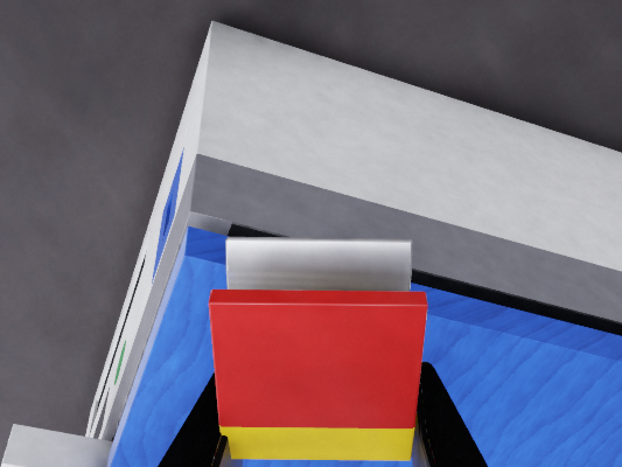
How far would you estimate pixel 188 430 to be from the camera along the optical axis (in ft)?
0.366

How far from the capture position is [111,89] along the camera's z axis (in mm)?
258

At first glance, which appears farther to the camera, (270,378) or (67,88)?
(67,88)

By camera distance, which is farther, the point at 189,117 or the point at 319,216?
the point at 189,117

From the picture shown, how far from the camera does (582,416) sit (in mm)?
193

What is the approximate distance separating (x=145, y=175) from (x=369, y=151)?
0.309ft

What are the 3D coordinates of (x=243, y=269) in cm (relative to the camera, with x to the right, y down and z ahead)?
(-0.9, 0.5, 11.6)

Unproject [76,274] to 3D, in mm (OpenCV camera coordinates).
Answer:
(-85, 15, 304)

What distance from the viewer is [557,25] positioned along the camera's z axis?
25.2 cm

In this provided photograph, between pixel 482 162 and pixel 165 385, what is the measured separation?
11.0cm

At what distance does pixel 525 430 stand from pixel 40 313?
0.194 meters

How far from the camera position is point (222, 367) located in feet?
0.341

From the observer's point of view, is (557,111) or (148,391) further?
(557,111)

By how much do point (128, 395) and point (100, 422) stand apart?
7.1 cm

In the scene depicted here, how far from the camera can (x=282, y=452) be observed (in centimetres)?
11.3

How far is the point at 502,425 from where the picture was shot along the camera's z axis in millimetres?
194

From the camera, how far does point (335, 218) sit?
186 mm

